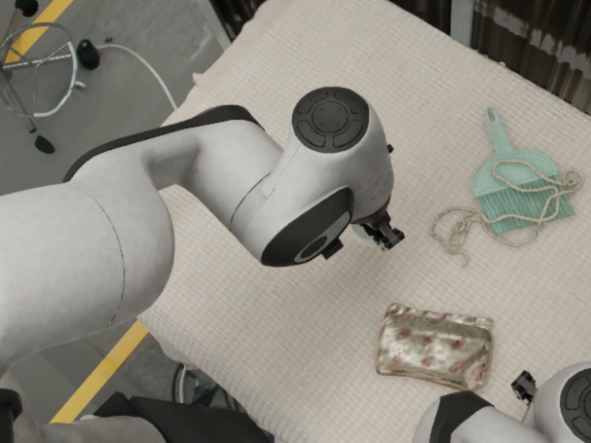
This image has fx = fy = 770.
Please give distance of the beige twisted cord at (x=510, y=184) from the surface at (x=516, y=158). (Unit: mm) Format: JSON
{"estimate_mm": 44}
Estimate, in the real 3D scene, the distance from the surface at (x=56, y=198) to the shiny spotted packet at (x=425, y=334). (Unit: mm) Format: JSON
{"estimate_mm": 653}
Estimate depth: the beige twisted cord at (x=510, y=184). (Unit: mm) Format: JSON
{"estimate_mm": 1085}
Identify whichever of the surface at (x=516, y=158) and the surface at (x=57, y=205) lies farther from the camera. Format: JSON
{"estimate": "surface at (x=516, y=158)"}
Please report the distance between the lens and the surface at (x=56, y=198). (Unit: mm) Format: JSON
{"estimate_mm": 505}
